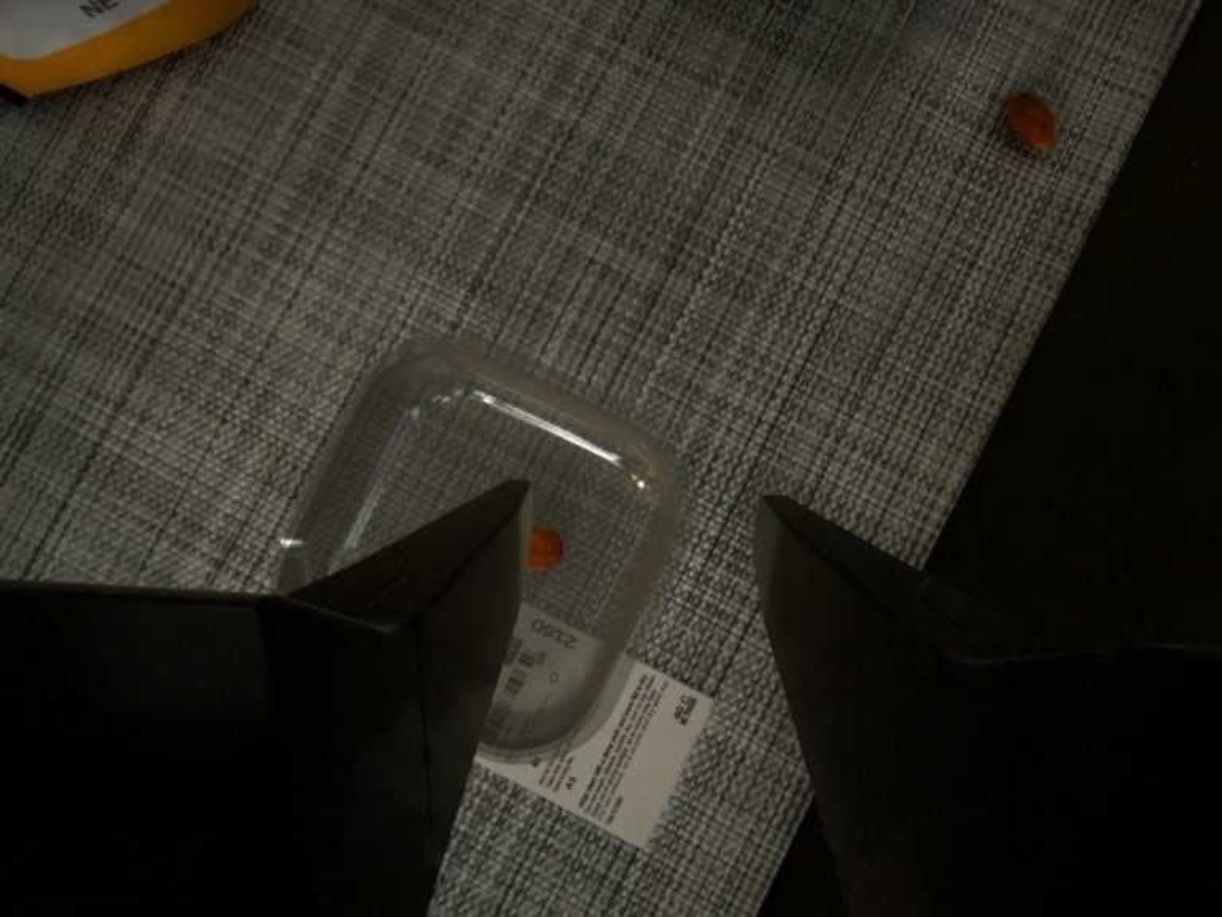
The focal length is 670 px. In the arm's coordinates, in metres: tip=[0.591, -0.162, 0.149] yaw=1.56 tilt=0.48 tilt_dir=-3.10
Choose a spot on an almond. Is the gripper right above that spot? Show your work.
Almond: at (1027, 109)
Going straight down, the gripper lands at: (633, 512)
Gap right in the picture ≈ 0.106 m
Gap up in the picture ≈ 0.122 m
Picture right, in the arm's axes = (cos(yaw), sin(yaw)) = (cos(1.56), sin(1.56)) = (0.011, 1.000)
Picture up, in the arm's axes = (-sin(yaw), cos(yaw)) = (-1.000, 0.011)
Move = gap right × picture right + gap up × picture up = 0.106 × (0.011, 1.000) + 0.122 × (-1.000, 0.011) = (-0.121, 0.107) m
Target = tip + move = (0.591, -0.162) + (-0.121, 0.107) = (0.470, -0.055) m
Length of the move = √((-0.121)² + 0.107²) = 0.162 m
Lined up (within 0.02 m)? 0.162 ≥ 0.02, so no
